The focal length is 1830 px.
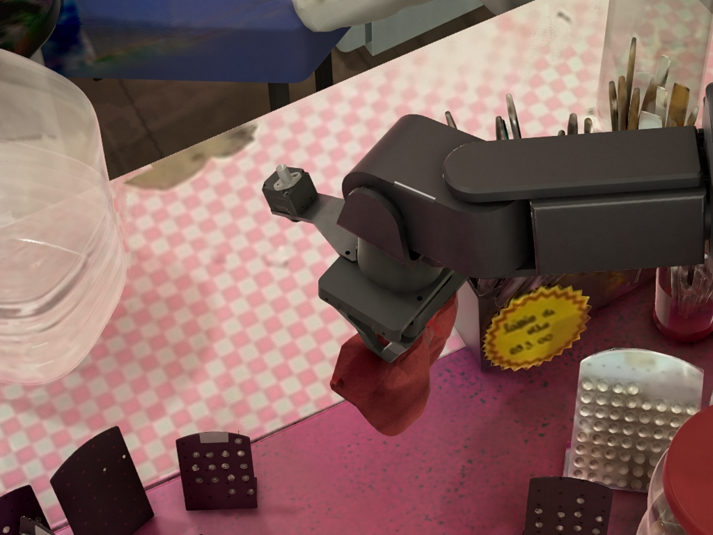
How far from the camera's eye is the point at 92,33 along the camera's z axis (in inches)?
94.83

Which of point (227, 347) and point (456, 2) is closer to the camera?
point (227, 347)

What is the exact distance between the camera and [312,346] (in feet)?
4.746

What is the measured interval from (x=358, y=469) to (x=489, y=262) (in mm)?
331

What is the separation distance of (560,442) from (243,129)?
41.4cm

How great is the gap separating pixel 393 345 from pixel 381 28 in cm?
185.4

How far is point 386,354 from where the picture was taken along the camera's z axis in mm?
1248

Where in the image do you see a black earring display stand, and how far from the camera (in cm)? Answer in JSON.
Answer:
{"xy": [111, 476], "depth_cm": 130.3}

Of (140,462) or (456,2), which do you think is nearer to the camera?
(140,462)

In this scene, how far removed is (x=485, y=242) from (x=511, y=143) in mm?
60

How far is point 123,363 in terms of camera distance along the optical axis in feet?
4.730

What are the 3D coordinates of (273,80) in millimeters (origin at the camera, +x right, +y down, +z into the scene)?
(-111, -251, 2456)

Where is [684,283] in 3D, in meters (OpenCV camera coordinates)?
(0.251, 0.013, 1.401)

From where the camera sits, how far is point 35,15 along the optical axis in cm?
235.7

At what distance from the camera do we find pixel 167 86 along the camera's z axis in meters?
3.029

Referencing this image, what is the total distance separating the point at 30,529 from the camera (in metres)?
1.248

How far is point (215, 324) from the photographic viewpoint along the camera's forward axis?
4.798ft

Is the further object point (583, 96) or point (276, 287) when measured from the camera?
point (583, 96)
